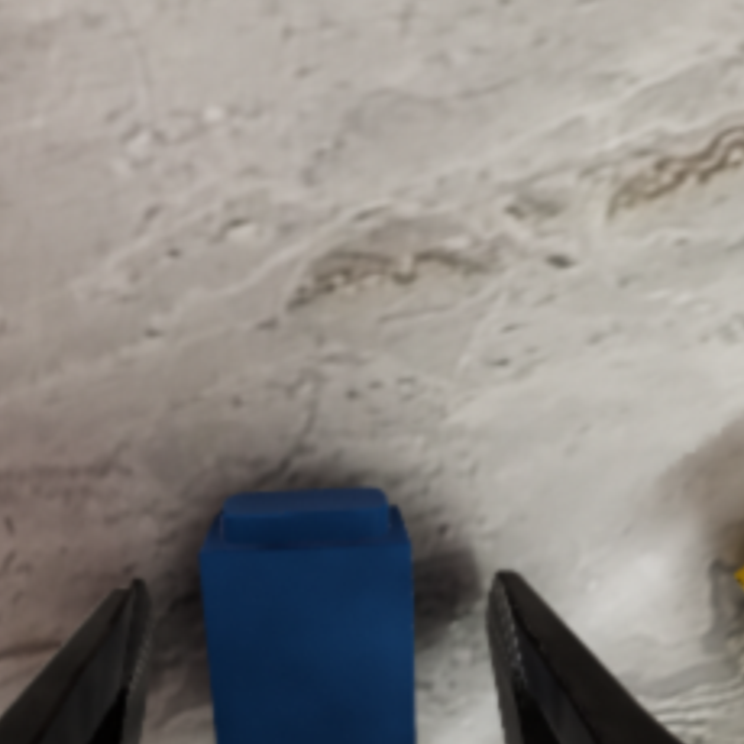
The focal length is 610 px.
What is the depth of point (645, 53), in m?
0.09
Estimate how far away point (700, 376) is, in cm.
10.3
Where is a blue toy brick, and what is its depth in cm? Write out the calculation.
Location: (276, 622)
Edges: (207, 636), (413, 627)
Span in the image = √((413 − 207)² + (636 − 627)²) = 206 px
True span ≈ 3.2 cm
Distance = focal length × true span / span in the image = 610 × 3.2 / 206 = 9.5 cm
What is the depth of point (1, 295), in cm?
10.0
